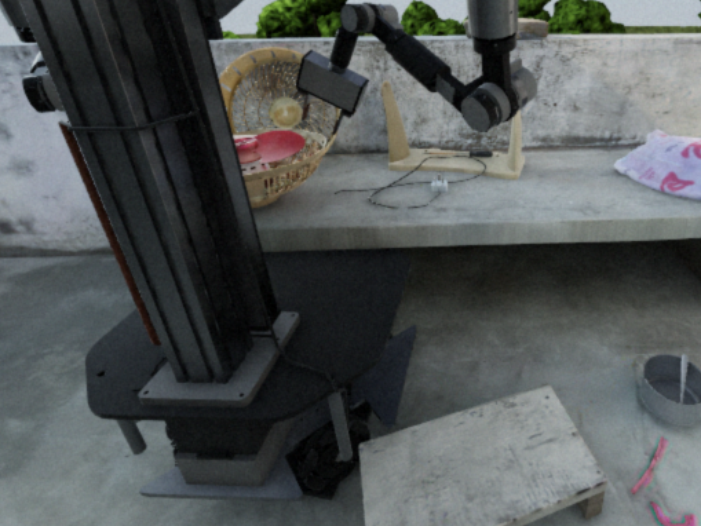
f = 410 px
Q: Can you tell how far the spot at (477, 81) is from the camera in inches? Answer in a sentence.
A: Along the camera's viewing axis, the spot at (477, 81) is 27.7 inches out.
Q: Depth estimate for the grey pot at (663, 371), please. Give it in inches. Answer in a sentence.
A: The photo places the grey pot at (663, 371) at a depth of 34.7 inches.
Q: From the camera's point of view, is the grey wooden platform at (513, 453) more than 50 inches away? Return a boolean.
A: false
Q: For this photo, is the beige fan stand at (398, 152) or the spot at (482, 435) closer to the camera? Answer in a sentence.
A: The nearer to the camera, of the beige fan stand at (398, 152) and the spot at (482, 435), is the spot at (482, 435).
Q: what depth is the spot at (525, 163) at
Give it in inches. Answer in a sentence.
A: The spot at (525, 163) has a depth from the camera of 46.8 inches.
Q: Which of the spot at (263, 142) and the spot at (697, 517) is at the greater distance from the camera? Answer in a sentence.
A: Comparing the spot at (697, 517) and the spot at (263, 142), the more distant object is the spot at (263, 142).
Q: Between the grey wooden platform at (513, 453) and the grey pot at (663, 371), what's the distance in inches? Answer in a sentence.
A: The estimated distance from the grey pot at (663, 371) to the grey wooden platform at (513, 453) is 18.4 inches.
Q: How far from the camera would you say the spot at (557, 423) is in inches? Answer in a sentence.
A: From the viewpoint of this photo, the spot at (557, 423) is 31.3 inches away.
